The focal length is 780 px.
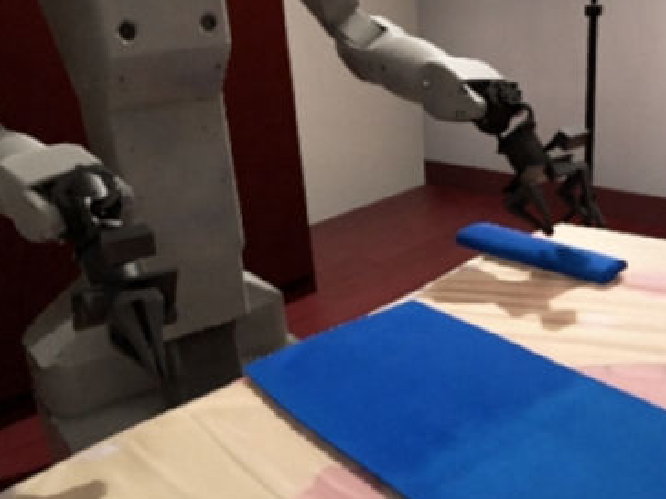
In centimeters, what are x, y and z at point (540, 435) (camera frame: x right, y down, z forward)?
(21.5, 19.3, 77.3)

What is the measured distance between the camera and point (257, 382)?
3.094 feet

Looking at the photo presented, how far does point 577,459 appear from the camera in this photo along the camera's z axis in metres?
0.729

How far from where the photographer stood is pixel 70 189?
2.735 ft

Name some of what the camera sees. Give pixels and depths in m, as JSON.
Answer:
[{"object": "rolled blue towel", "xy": [549, 249], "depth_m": 1.182}, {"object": "black tripod stand", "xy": [591, 68], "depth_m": 2.032}]

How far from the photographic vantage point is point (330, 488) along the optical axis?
74.9 centimetres

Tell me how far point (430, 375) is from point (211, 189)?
0.564 metres

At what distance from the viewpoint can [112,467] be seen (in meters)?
0.822

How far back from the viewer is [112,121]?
3.963ft

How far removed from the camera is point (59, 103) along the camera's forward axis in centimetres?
186.5

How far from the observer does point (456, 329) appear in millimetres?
1020

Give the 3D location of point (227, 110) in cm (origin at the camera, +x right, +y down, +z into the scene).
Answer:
(-27.0, -36.7, 216.6)
